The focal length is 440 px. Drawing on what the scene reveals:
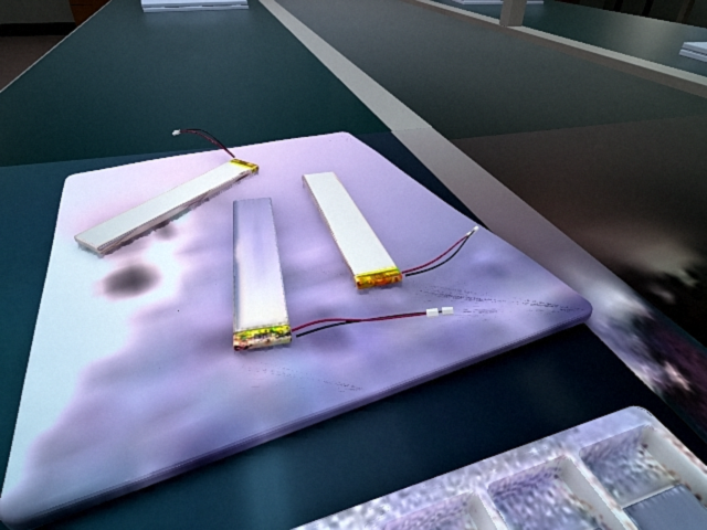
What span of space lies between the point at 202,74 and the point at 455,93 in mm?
334

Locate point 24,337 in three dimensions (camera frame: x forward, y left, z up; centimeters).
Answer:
(20.2, 14.9, -3.3)

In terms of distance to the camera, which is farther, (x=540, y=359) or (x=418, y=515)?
(x=540, y=359)

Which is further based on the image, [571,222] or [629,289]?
[571,222]

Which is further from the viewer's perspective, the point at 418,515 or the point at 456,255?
the point at 456,255

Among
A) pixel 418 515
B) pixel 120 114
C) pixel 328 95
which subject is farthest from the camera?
pixel 328 95

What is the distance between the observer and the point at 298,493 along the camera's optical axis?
0.483ft

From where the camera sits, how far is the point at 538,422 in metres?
0.170

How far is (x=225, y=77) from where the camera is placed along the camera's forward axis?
0.574 m

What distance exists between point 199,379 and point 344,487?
0.227 ft

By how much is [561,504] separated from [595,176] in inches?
12.73

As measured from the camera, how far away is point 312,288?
0.221 meters

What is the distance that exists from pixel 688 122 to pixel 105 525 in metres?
0.632

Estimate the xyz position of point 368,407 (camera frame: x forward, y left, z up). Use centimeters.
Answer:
(17.4, -0.6, -5.6)

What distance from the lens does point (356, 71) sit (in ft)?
2.004

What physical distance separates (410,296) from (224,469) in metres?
0.112

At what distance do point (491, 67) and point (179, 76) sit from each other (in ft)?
1.522

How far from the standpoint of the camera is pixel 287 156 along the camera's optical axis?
0.353m

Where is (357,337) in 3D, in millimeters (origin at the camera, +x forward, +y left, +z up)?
(195, -2, -32)

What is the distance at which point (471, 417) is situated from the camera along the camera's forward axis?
0.171 meters

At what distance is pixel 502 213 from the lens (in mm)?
299

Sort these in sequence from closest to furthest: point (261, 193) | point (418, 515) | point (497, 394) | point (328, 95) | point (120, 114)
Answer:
point (418, 515) < point (497, 394) < point (261, 193) < point (120, 114) < point (328, 95)

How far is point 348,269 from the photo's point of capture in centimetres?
22.9
